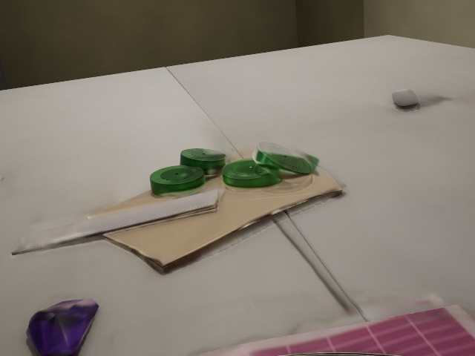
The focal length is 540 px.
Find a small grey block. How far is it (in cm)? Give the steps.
Pixel: (407, 99)
Opposite edges: (394, 101), (417, 97)
Size in pixels = sqrt((417 - 394)^2 + (101 - 97)^2) = 23 px
Real size ≈ 4.5 cm
Depth = focal length * real size / size in pixels = 540 * 4.5 / 23 = 105.7 cm
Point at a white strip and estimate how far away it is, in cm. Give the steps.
Pixel: (154, 212)
Opposite edges: (15, 246), (217, 198)
Size in pixels = sqrt((217 - 15)^2 + (246 - 198)^2) = 208 px
Real size ≈ 23.3 cm
Depth = focal length * real size / size in pixels = 540 * 23.3 / 208 = 60.5 cm
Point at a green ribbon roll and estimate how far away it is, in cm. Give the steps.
Pixel: (179, 180)
Opposite edges: (149, 180), (204, 180)
Size in pixels = 204 - 149 = 55 px
Real size ≈ 7.1 cm
Depth = focal length * real size / size in pixels = 540 * 7.1 / 55 = 69.7 cm
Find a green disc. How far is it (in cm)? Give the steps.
Pixel: (288, 166)
Opposite edges: (254, 149), (309, 176)
Size in pixels = sqrt((309 - 254)^2 + (176 - 149)^2) = 61 px
Real size ≈ 7.7 cm
Depth = focal length * real size / size in pixels = 540 * 7.7 / 61 = 68.2 cm
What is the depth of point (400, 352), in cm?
36.9
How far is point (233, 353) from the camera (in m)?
0.396
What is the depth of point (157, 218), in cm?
61.5
